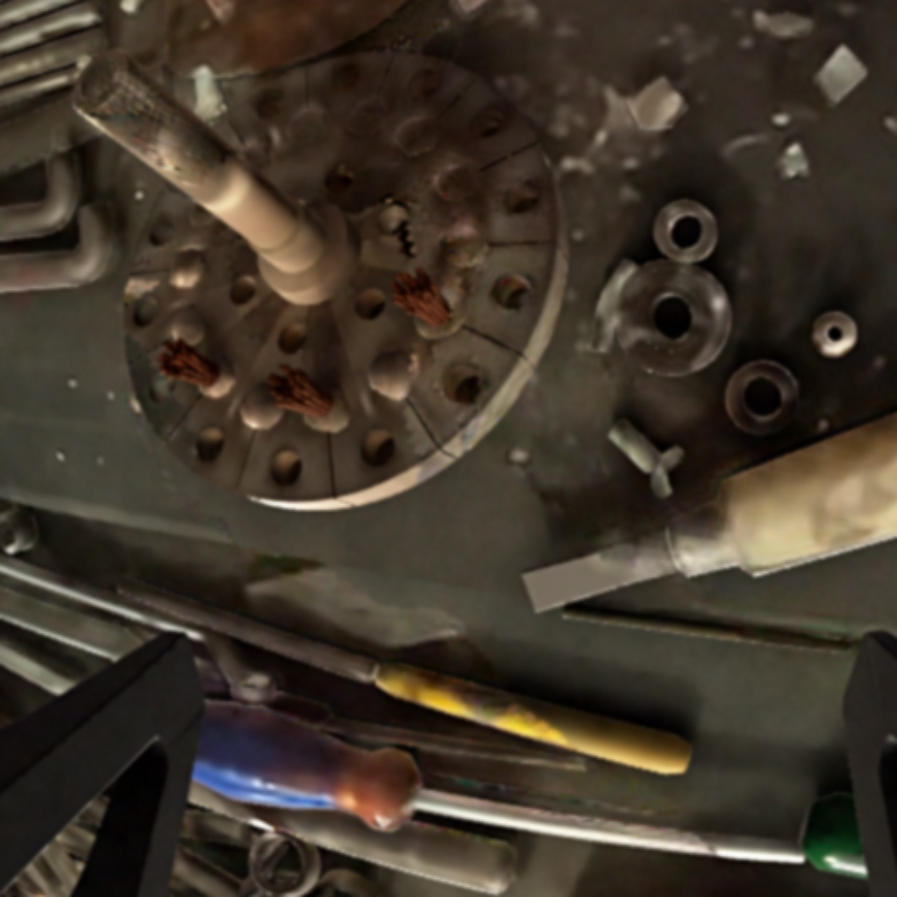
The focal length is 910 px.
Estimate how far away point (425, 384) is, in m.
0.220
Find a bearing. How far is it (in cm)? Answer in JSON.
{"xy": [646, 289], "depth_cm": 23.3}
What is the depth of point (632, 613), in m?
0.256
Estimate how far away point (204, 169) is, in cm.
17.9
